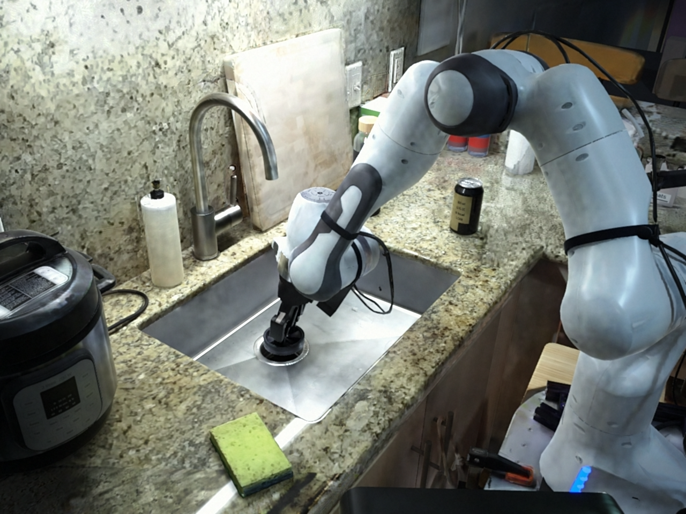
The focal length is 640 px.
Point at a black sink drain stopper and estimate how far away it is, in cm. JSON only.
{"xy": [298, 339], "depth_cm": 131.8}
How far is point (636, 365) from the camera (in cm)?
82.4
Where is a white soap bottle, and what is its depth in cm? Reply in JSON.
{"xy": [165, 252], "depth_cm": 119.1}
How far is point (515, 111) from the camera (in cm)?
80.1
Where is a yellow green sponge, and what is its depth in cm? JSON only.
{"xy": [237, 452], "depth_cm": 86.5}
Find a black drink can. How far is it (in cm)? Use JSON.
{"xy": [471, 199], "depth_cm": 138.7}
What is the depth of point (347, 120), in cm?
161.0
